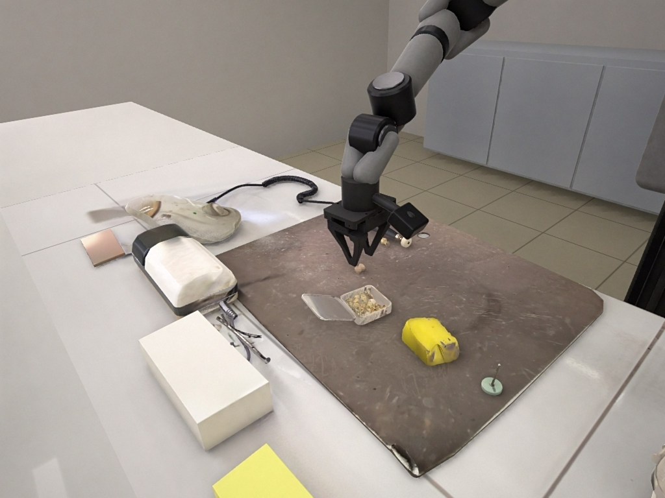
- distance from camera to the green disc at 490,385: 48.7 cm.
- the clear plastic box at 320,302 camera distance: 59.1 cm.
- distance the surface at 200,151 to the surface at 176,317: 81.4 cm.
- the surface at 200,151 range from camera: 129.7 cm.
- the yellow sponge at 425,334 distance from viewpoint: 53.6 cm.
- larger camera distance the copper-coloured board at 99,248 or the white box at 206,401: The copper-coloured board.
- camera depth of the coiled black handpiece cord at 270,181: 104.1 cm.
